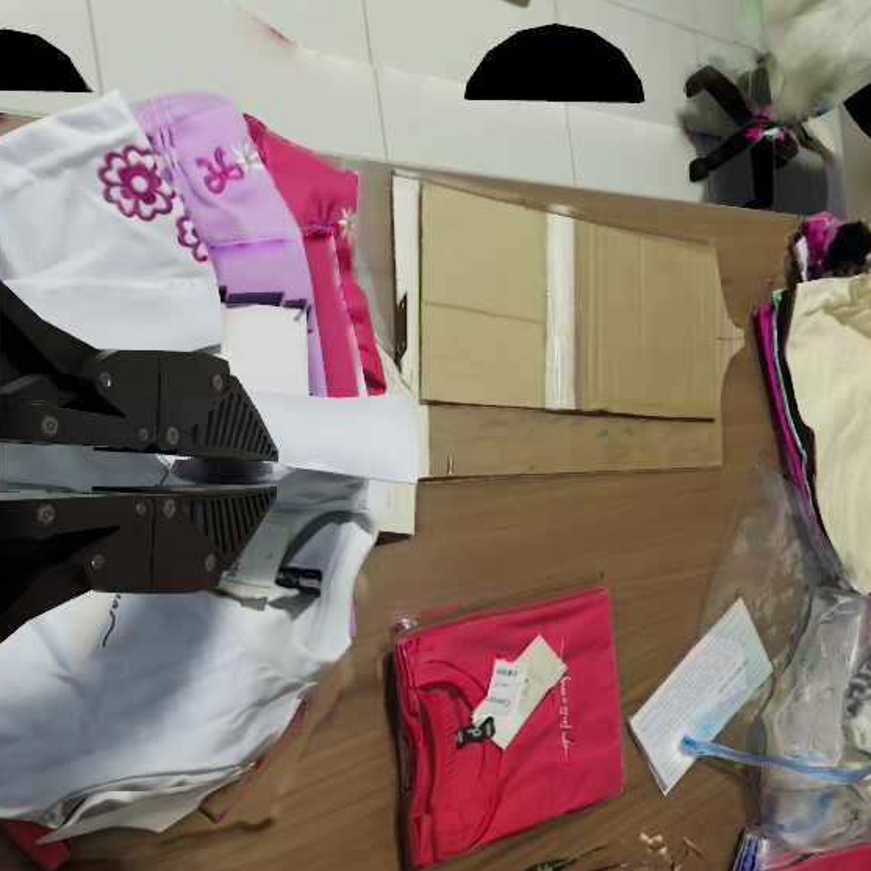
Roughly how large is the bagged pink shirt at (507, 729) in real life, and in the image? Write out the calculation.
Physical span ≈ 19.8 cm
Endpoints: (496, 607), (517, 835)
Apparent span = sqrt((517 - 496)^2 + (835 - 607)^2) = 229 px
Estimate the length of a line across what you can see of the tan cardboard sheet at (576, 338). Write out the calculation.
Physical span ≈ 18.7 cm
Endpoints: (572, 409), (585, 222)
Apparent span = sqrt((585 - 572)^2 + (409 - 222)^2) = 187 px
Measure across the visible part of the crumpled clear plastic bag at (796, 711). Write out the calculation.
Physical span ≈ 34.9 cm
Endpoints: (774, 835), (828, 539)
Apparent span = sqrt((828 - 774)^2 + (835 - 539)^2) = 301 px
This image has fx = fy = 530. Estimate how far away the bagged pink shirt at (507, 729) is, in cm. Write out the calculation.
Depth = focal length * physical span / apparent span = 530 * 19.8 / 229 = 45.8 cm
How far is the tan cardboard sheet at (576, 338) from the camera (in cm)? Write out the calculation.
Depth = focal length * physical span / apparent span = 530 * 18.7 / 187 = 53.0 cm
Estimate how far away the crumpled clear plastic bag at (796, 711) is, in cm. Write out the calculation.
Depth = focal length * physical span / apparent span = 530 * 34.9 / 301 = 61.5 cm
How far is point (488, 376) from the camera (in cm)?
48.0
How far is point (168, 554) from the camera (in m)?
0.14
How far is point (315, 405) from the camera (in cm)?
27.1
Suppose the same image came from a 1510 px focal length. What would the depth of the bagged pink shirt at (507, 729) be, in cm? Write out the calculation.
Depth = focal length * physical span / apparent span = 1510 * 19.8 / 229 = 130.6 cm
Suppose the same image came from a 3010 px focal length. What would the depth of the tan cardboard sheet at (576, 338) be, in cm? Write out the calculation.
Depth = focal length * physical span / apparent span = 3010 * 18.7 / 187 = 301.0 cm
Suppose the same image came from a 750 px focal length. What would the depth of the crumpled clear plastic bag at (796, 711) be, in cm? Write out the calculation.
Depth = focal length * physical span / apparent span = 750 * 34.9 / 301 = 87.0 cm
